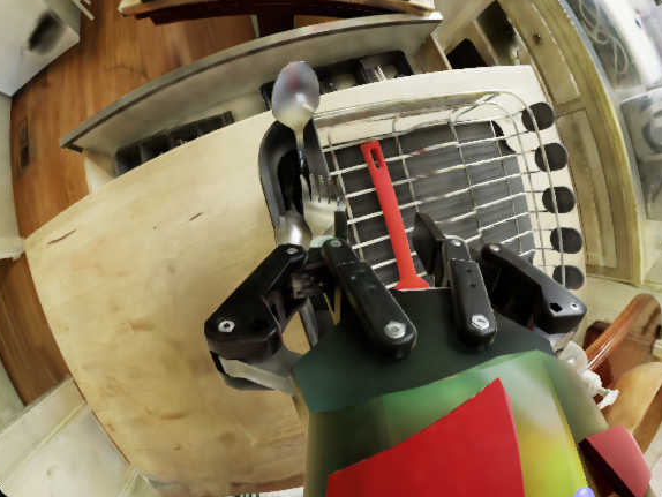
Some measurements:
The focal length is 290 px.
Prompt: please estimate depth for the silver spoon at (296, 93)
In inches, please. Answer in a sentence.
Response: From the lens, the silver spoon at (296, 93) is about 8.2 in away.

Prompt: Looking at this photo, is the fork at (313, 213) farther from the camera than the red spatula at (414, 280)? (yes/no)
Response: No

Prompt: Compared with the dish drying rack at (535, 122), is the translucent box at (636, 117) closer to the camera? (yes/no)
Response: No

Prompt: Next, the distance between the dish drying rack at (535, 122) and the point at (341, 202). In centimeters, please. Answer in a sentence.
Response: In the real scene, the dish drying rack at (535, 122) and the point at (341, 202) are separated by 30.3 cm, point to point.

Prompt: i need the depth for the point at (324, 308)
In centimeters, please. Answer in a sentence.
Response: Along the camera's viewing axis, the point at (324, 308) is 33.1 cm out.

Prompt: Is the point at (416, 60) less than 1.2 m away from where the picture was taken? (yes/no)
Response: Yes

